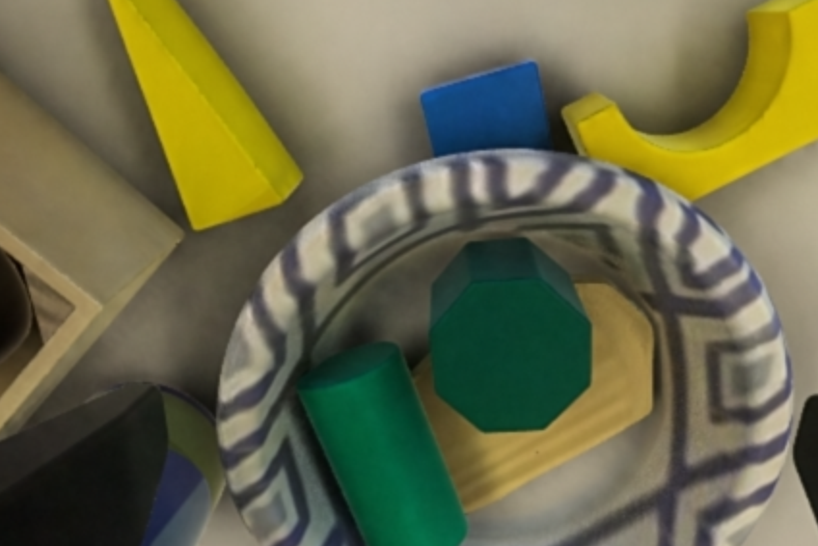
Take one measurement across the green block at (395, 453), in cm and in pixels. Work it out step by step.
Actual span ≈ 3.0 cm
Opposite edges: (337, 478), (435, 438)
Span in the image = sqrt((435 - 337)^2 + (478 - 438)^2) = 106 px
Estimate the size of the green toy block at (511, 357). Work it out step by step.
Actual span ≈ 5.1 cm
Opposite edges: (505, 239), (515, 432)
Span in the image = sqrt((515 - 505)^2 + (432 - 239)^2) = 193 px
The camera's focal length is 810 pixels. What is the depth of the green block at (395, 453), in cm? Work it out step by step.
Distance from the camera = focal length * actual span / span in the image = 810 * 3.0 / 106 = 22.9 cm
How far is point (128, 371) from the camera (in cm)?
24.7
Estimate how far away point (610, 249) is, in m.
0.211
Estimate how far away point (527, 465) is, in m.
0.245
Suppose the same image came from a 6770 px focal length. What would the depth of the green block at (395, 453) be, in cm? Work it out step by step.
Distance from the camera = focal length * actual span / span in the image = 6770 * 3.0 / 106 = 191.6 cm
